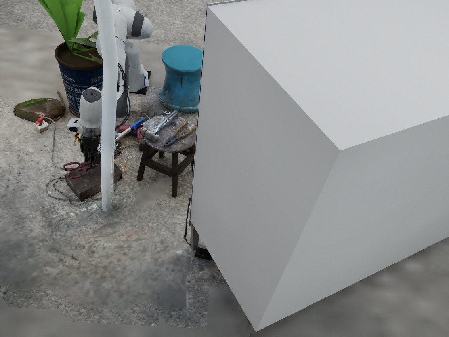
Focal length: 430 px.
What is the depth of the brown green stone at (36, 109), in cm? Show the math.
True size ~ 24.7 cm
Opposite edges: (13, 113), (63, 106)
Size in pixels = sqrt((63 - 13)**2 + (113 - 106)**2) = 50 px
Depth = focal length * true size / size in pixels = 430 * 24.7 / 50 = 212.4 cm
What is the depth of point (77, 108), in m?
2.166
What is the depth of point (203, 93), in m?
1.171
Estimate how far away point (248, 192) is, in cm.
112.7
